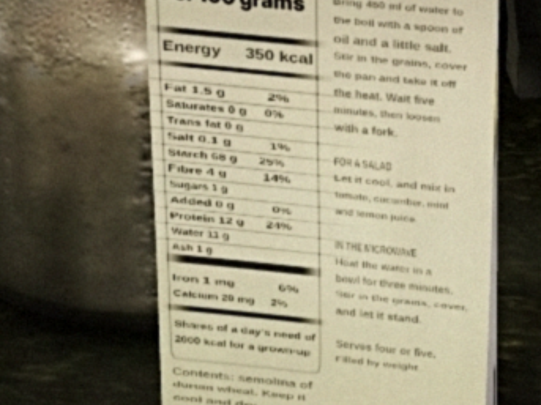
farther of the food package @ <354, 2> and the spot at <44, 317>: spot at <44, 317>
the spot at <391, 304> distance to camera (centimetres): 72.4
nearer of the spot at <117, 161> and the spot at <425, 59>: spot at <425, 59>
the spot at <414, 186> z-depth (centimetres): 70.4
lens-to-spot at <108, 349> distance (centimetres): 81.1
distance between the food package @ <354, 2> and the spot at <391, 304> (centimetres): 9.3
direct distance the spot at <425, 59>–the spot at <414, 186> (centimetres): 3.9
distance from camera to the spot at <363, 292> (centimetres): 72.4
